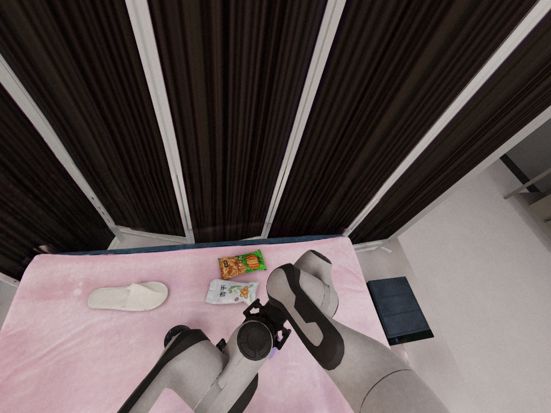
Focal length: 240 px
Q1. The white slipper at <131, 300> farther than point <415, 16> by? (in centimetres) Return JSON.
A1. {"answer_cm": 27.4}

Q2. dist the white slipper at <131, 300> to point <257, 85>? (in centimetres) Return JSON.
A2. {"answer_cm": 91.3}

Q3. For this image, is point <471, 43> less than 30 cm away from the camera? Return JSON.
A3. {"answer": false}

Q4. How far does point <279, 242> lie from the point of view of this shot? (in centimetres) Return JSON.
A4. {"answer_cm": 118.7}

